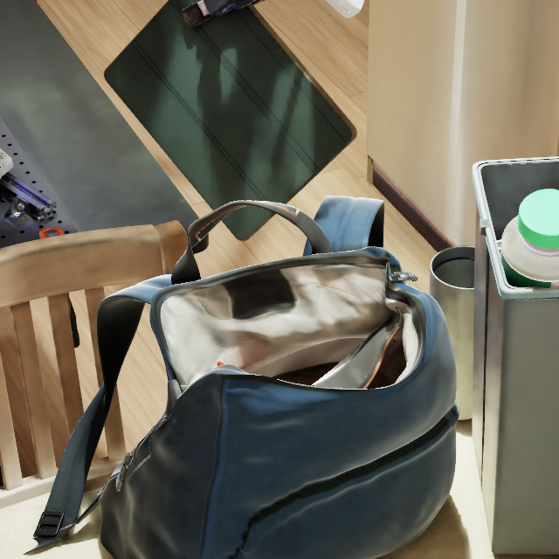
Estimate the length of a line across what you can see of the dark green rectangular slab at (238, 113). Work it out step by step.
True size ≈ 25.0 cm
Edge pixels: (155, 14), (301, 189)
Size in pixels = √((301 - 155)² + (189 - 14)²) = 228 px
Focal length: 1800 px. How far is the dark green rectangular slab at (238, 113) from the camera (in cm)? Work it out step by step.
Distance from the camera = focal length · true size / size in pixels = 1800 · 25.0 / 228 = 197.4 cm
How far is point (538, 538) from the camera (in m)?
1.852
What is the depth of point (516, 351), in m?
1.687
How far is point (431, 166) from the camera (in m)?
3.502
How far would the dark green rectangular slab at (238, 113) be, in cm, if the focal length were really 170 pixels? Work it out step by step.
Distance from the camera = focal length · true size / size in pixels = 170 · 25.0 / 228 = 18.6 cm
